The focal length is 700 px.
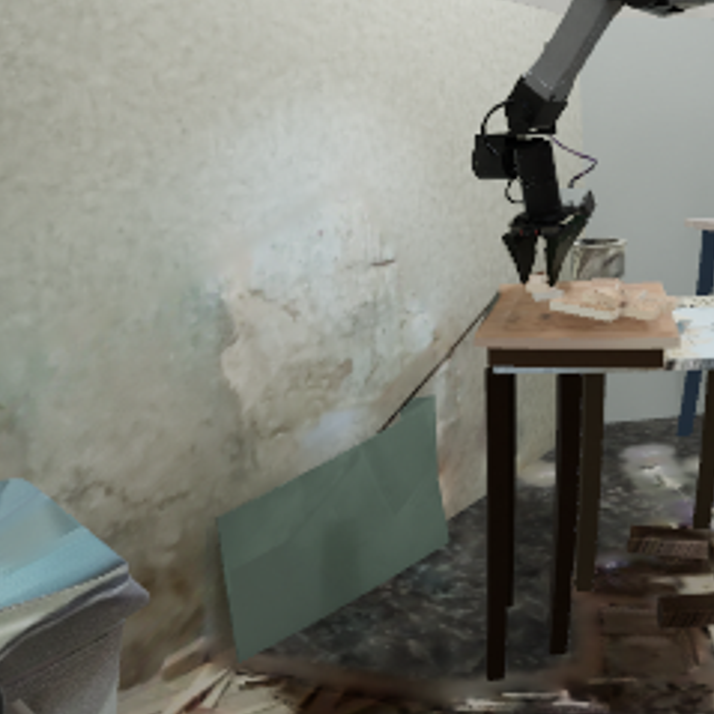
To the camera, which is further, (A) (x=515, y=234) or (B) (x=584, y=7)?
(A) (x=515, y=234)

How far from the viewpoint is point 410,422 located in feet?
4.737

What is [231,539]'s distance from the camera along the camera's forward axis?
115.2 centimetres

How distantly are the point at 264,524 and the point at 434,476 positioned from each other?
443 millimetres

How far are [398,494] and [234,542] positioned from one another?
1.294 feet

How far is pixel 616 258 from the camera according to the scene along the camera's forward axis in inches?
48.57

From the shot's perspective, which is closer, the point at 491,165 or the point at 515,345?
the point at 515,345

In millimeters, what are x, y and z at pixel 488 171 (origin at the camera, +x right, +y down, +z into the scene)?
(197, -275, 1013)

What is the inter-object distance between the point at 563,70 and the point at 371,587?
3.349ft

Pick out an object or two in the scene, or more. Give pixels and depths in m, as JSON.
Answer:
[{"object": "green board", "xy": [348, 527], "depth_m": 1.330}, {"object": "wooden board", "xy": [506, 330], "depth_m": 0.886}]

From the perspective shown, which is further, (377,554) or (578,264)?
(377,554)

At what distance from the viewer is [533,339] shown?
84.3cm

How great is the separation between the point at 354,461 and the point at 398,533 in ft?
0.679

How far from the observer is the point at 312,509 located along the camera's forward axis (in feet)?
4.165

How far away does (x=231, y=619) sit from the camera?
1153mm

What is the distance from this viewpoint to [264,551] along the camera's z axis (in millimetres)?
1198

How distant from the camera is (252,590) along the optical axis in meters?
1.180

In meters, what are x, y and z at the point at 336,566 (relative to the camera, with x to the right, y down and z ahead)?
(-0.041, 0.401, 1.310)
